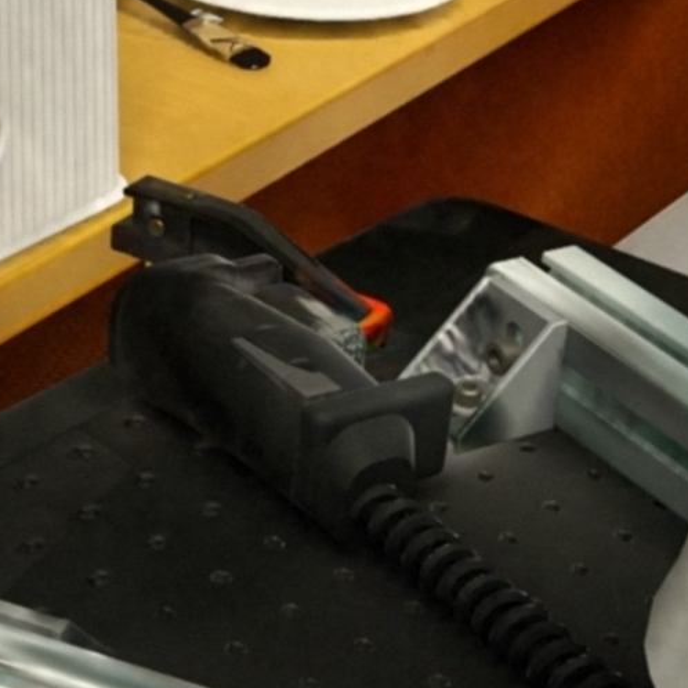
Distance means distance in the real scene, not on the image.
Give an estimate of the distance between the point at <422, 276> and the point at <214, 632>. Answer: 27.1cm
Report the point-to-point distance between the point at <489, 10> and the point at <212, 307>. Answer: 54.2cm
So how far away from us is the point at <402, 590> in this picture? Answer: 70.4cm
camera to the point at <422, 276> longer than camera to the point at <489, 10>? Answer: No
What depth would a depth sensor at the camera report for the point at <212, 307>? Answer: 75.9cm
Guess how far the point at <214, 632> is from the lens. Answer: 67.8cm
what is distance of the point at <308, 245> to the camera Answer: 159.8cm
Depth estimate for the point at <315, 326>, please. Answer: 76.4cm
